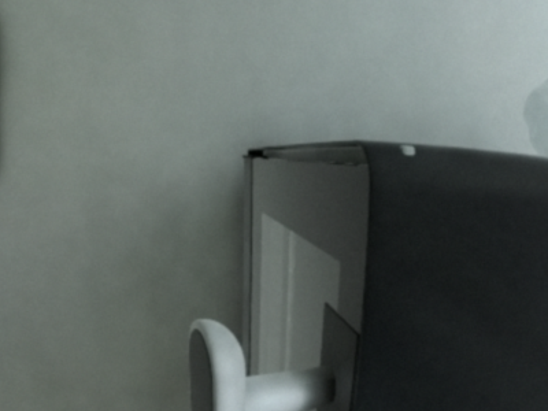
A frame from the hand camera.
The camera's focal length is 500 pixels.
<question>depth of point x=347, y=341
(Unit: cm)</question>
<answer>11.9 cm.</answer>
<question>Estimate the distance between the camera and point x=451, y=410. (Unit: cm)</question>
<answer>11.5 cm.</answer>
<question>Is point x=530, y=222 less than 5 cm from the camera? Return a boolean.</question>
<answer>False</answer>
<question>Where along the depth axis is point x=70, y=265, counting from the camera (cm)?</question>
<answer>30.6 cm.</answer>
<question>how far apart point x=58, y=378 and point x=347, y=341
(Unit: cm)</question>
<answer>27.4 cm.</answer>
